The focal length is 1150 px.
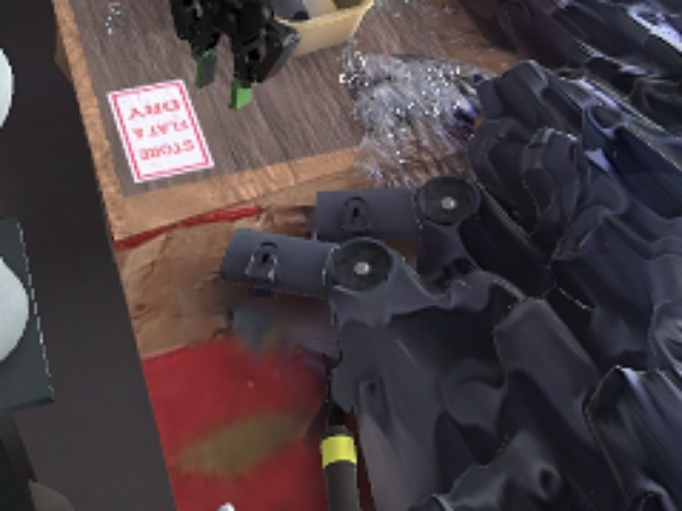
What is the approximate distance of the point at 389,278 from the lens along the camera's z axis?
104.5 centimetres

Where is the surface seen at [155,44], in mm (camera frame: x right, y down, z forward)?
(-205, -235, 1300)

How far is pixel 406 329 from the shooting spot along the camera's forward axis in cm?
102.4

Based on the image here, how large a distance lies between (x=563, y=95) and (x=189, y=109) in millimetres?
395

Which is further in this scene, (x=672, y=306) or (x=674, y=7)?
(x=674, y=7)

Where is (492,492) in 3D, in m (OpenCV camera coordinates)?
(0.122, 0.190, 0.923)

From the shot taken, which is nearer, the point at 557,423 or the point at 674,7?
the point at 557,423

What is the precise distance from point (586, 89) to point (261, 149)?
345mm

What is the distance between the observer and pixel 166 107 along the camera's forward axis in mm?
1243

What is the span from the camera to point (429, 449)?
3.225ft

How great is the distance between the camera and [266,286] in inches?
42.67

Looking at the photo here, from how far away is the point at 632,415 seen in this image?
0.883m

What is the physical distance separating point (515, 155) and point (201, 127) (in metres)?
0.331

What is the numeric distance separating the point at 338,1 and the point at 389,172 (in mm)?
260

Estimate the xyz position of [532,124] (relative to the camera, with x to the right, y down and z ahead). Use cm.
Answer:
(20.2, -13.9, 120.7)

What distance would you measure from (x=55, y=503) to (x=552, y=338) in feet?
2.111

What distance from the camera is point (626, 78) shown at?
4.106 feet

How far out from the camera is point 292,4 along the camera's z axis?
4.135ft

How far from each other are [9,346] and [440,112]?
50.2 centimetres

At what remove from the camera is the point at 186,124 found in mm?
1229
